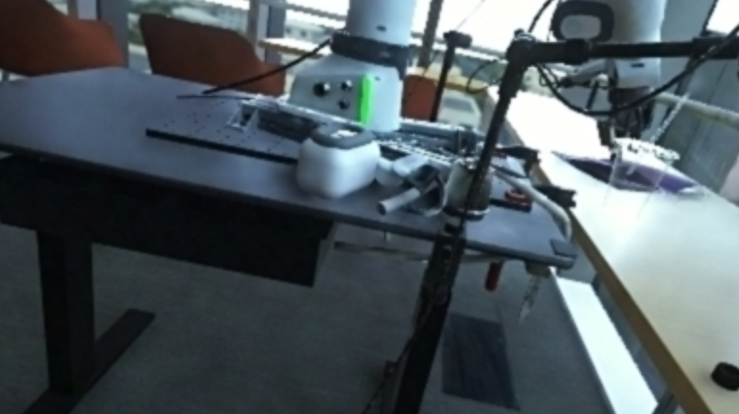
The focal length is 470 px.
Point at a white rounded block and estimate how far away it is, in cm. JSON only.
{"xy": [331, 160], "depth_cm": 58.3}
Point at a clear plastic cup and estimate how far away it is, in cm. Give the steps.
Position in the image: (628, 183)
Opposite edges: (626, 220), (645, 153)
Size in pixels = √((645 - 626)² + (220 - 153)²) = 70 px
Real size ≈ 11.7 cm
Distance from the camera = focal length × real size / size in pixels = 470 × 11.7 / 70 = 78.6 cm
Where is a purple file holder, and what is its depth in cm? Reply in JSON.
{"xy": [599, 171], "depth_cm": 109.7}
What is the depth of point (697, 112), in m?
1.417
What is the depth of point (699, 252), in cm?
72.0
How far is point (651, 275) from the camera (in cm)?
60.0
